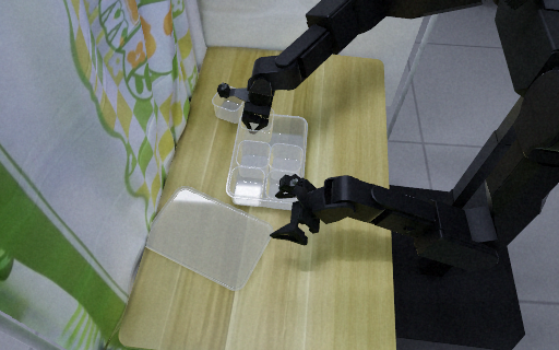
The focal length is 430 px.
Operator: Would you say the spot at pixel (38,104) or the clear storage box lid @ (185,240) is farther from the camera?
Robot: That's the clear storage box lid @ (185,240).
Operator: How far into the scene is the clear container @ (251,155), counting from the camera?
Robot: Roughly 1186 millimetres from the viewpoint.
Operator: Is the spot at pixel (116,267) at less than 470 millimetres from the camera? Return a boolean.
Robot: false
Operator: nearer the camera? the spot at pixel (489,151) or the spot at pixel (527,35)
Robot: The spot at pixel (527,35) sits closer.
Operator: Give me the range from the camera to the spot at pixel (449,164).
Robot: Looks like 2129 millimetres.
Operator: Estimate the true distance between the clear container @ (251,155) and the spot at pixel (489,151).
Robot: roughly 628 millimetres
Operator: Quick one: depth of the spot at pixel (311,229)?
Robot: Roughly 879 millimetres from the viewpoint.
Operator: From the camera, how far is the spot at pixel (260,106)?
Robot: Depth: 1057 millimetres.
